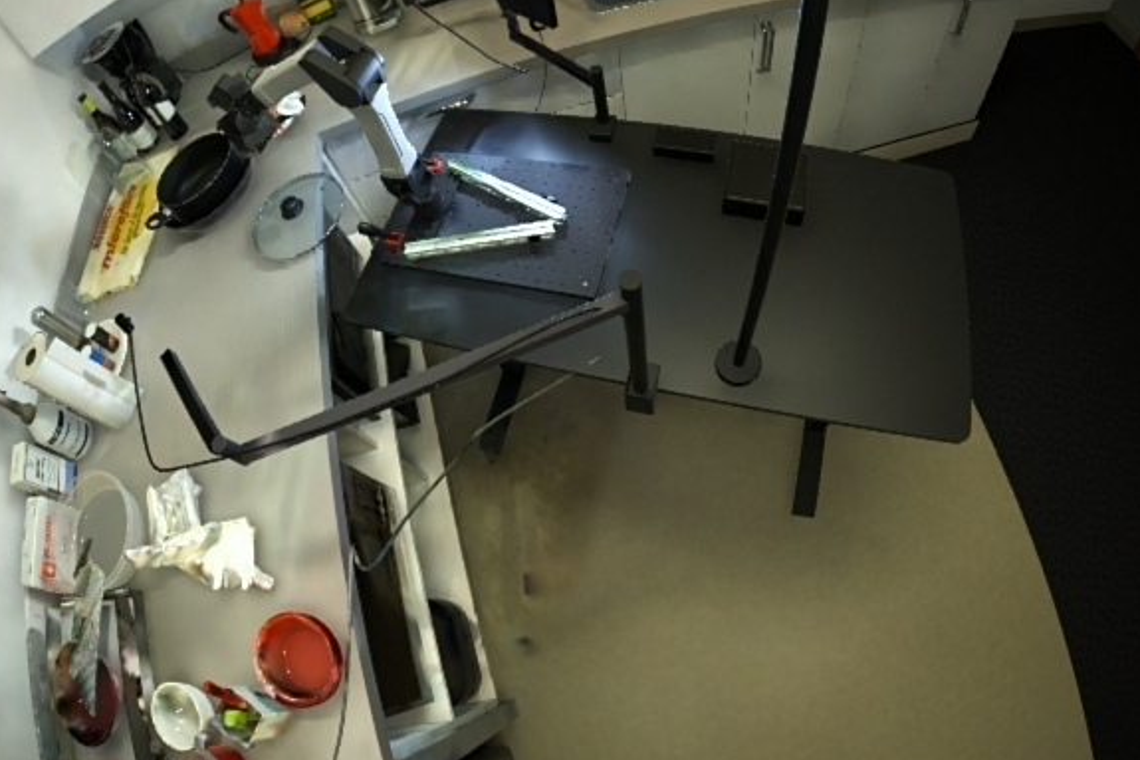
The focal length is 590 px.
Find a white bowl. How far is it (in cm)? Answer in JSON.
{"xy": [181, 711], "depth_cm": 75.5}
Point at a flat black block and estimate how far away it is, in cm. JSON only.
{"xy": [688, 143], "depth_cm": 117.5}
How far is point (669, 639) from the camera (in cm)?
151.4
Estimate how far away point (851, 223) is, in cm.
105.3
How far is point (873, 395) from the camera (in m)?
0.885
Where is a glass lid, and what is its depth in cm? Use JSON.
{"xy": [302, 209], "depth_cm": 124.9}
